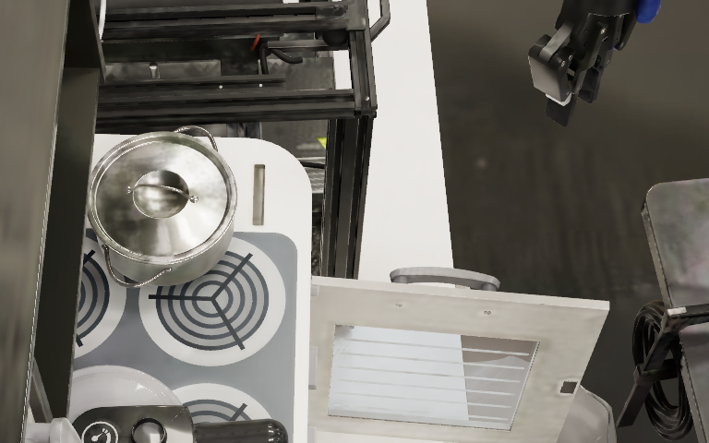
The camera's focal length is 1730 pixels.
1. What distance is there between the point at (682, 52) and the silver pot lid seen at (183, 205)?
2.04 m
2. Judging from the image, how far is the point at (466, 49) from the point at (605, 271)?
0.51 m
3. What's the distance to the point at (654, 84) from the camera position?
3.20 m
4. From where this photo was taken, how far away is the point at (682, 52)?
3.24 m
5. Checking: how far is the silver pot lid seen at (183, 205) from my camera right now?
1.37 m
6. Estimate the distance from the camera to the point at (245, 169).
1.45 m
7. Give the 3D distance separating the point at (654, 84) and the point at (245, 169).
1.87 m
8. What's the distance to the point at (691, 375) from the camera position?
1.73 m
